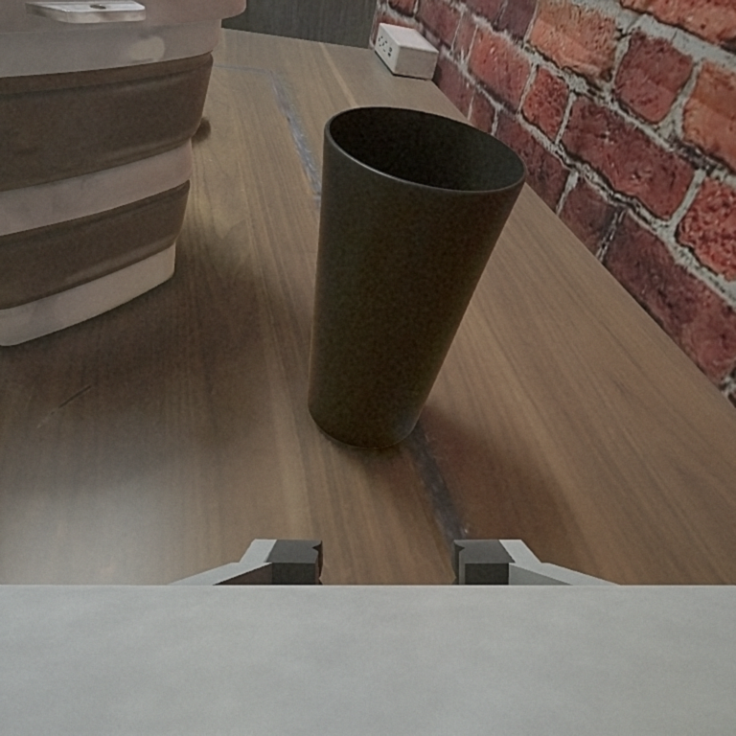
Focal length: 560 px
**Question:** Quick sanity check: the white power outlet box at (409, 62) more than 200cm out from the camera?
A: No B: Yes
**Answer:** A

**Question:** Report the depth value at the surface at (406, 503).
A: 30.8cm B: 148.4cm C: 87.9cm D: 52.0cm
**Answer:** A

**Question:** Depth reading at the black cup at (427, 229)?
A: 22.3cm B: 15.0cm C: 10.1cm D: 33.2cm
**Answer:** A

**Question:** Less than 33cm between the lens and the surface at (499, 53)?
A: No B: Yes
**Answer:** A

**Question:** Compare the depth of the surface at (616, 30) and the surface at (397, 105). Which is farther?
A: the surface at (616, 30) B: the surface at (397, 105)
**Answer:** B

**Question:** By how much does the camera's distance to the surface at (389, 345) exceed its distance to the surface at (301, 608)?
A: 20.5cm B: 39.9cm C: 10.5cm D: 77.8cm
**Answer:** A

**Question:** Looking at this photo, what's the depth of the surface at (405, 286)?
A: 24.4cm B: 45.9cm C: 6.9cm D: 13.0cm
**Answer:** A

